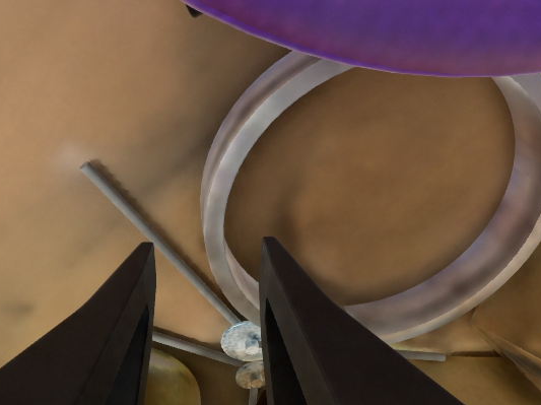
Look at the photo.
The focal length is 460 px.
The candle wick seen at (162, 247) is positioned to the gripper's left.
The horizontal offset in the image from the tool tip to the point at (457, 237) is 7.7cm to the right.
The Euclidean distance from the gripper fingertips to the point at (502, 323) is 10.7cm.
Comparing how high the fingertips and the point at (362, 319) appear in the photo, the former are higher.
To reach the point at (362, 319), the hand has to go right.
